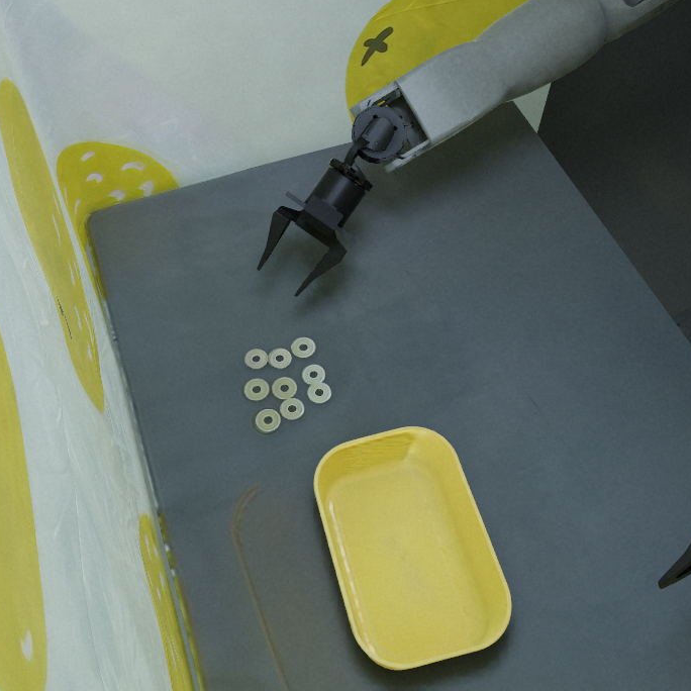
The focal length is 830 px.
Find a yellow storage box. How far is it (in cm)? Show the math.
Pixel: (418, 589)
Endpoints: (381, 432), (444, 659)
Apparent span = √((444 - 381)² + (659 - 432)²) = 236 px
Physical span ≈ 24.6 cm
Distance = focal length × physical span / apparent span = 830 × 24.6 / 236 = 86.5 cm
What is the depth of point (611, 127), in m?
2.403
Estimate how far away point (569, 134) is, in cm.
238.8
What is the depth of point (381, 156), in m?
0.994
